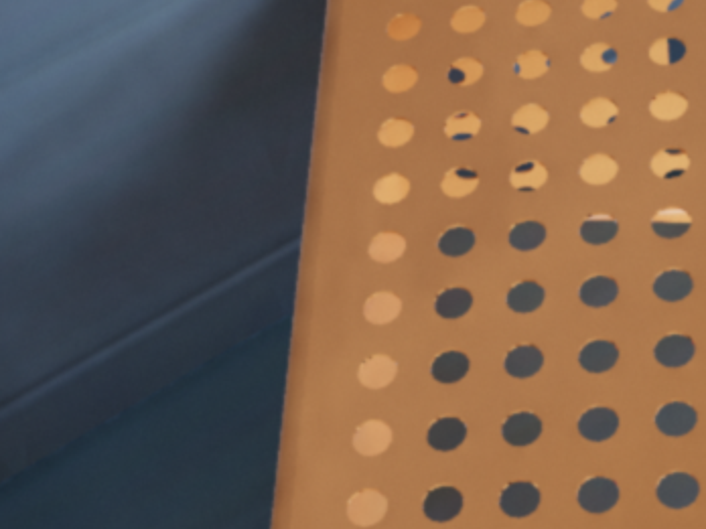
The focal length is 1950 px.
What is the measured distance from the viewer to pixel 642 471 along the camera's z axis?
1.214ft

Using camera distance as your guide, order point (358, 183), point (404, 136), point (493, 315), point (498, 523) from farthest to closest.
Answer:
point (404, 136) → point (358, 183) → point (493, 315) → point (498, 523)

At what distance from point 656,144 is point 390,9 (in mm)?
77

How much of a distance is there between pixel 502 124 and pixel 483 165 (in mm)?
11

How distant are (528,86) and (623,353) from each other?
0.241 feet

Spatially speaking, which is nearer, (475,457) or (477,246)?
(475,457)

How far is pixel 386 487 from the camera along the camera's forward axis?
383 millimetres

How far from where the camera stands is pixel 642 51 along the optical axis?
426mm

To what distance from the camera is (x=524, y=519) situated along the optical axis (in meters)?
0.37

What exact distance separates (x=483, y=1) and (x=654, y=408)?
116mm

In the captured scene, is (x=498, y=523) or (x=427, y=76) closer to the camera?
(x=498, y=523)

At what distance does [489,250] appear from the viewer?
1.336 ft

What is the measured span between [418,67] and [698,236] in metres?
0.08

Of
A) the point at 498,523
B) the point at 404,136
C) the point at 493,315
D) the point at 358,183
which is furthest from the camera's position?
the point at 404,136

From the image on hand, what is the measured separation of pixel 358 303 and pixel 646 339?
0.204 feet

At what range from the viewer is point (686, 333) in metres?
0.38

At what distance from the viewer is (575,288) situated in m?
0.40

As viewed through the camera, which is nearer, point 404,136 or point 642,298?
point 642,298

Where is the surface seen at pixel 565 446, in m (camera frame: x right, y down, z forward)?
(0.041, 0.035, 0.377)

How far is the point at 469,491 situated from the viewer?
37.7cm

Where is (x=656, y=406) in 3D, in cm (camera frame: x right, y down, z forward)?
(5.9, 2.8, 37.7)

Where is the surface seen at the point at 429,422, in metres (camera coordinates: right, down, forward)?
(0.015, 0.032, 0.388)

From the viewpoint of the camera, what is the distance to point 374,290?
40.9 centimetres
